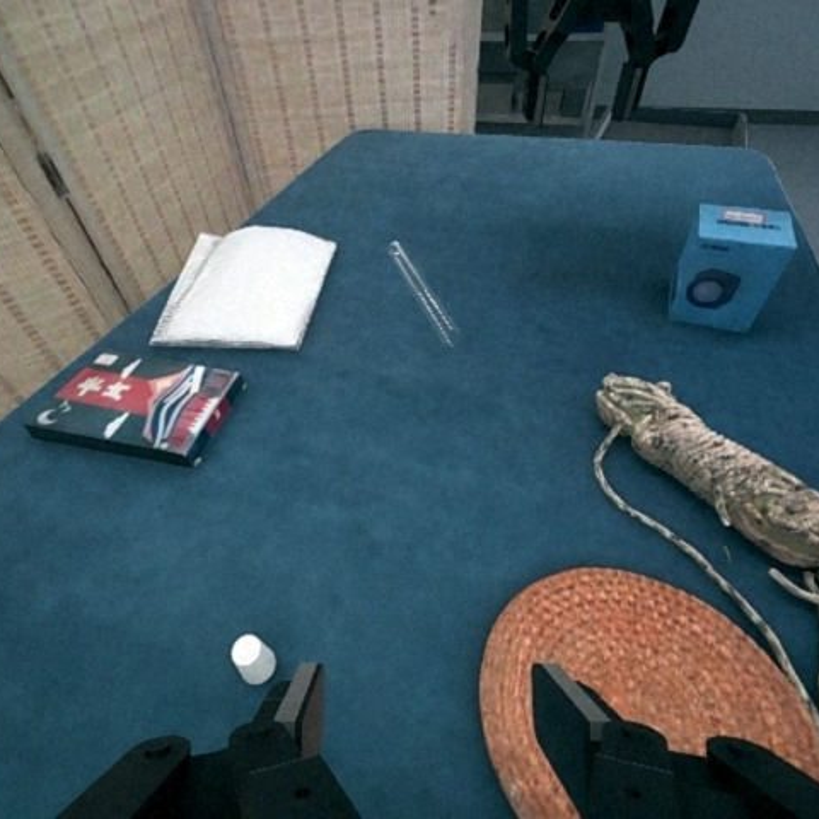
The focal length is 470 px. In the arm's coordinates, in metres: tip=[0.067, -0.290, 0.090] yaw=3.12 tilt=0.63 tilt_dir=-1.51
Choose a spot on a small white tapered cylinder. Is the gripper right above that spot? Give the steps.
Small white tapered cylinder: at (263, 664)
Spot straight below the gripper: (426, 766)
Gap right in the picture ≈ -0.085 m
Gap up in the picture ≈ 0.042 m
Picture right, in the arm's axes = (cos(yaw), sin(yaw)) = (cos(3.12), sin(3.12)) = (-1.000, 0.022)
Picture up, in the arm's axes = (-sin(yaw), cos(yaw)) = (-0.022, -1.000)
Move = gap right × picture right + gap up × picture up = -0.085 × (-1.000, 0.022) + 0.042 × (-0.022, -1.000) = (0.084, -0.044) m
Target = tip + move = (0.067, -0.290) + (0.084, -0.044) = (0.151, -0.334) m
Distance to move = √(0.084² + (-0.044)²) = 0.095 m
Lined up (within 0.02 m)? 0.095 ≥ 0.02, so no
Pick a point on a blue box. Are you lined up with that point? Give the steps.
Blue box: at (722, 255)
Spot straight below the gripper: (426, 766)
Gap right in the picture ≈ 0.276 m
Gap up in the picture ≈ 0.346 m
Picture right, in the arm's axes = (cos(yaw), sin(yaw)) = (cos(3.12), sin(3.12)) = (-1.000, 0.022)
Picture up, in the arm's axes = (-sin(yaw), cos(yaw)) = (-0.022, -1.000)
Move = gap right × picture right + gap up × picture up = 0.276 × (-1.000, 0.022) + 0.346 × (-0.022, -1.000) = (-0.284, -0.340) m
Target = tip + move = (0.067, -0.290) + (-0.284, -0.340) = (-0.217, -0.630) m
Distance to move = √((-0.284)² + (-0.340)²) = 0.443 m
Lined up (within 0.02 m)? 0.443 ≥ 0.02, so no
